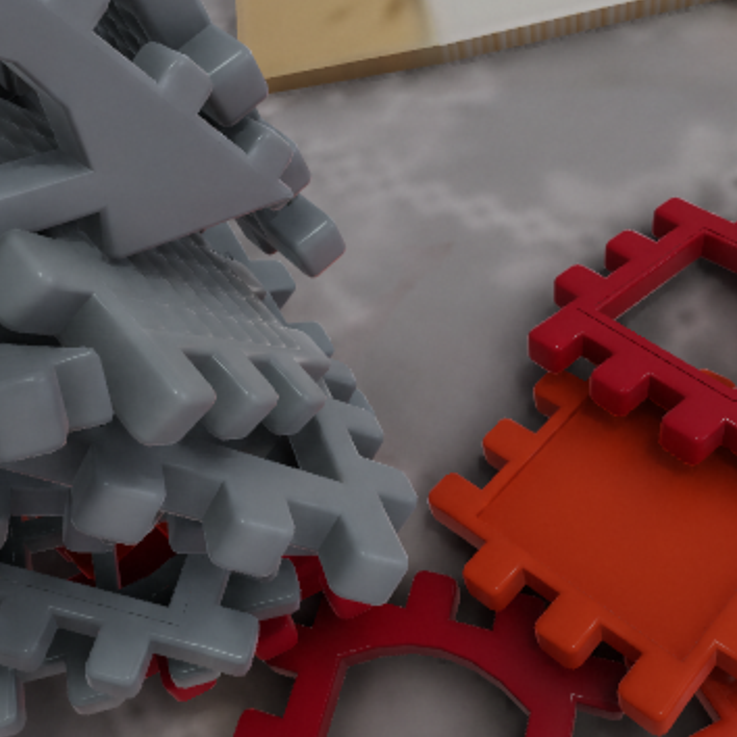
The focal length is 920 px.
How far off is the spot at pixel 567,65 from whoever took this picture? 21.5 centimeters
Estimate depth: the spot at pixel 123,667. 12.2 centimeters
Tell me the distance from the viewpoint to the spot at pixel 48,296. 7.6 centimeters
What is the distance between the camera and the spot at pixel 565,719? 13.6 centimeters
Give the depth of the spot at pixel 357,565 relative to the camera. 9.6 centimeters
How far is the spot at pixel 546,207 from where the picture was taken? 19.4 centimeters
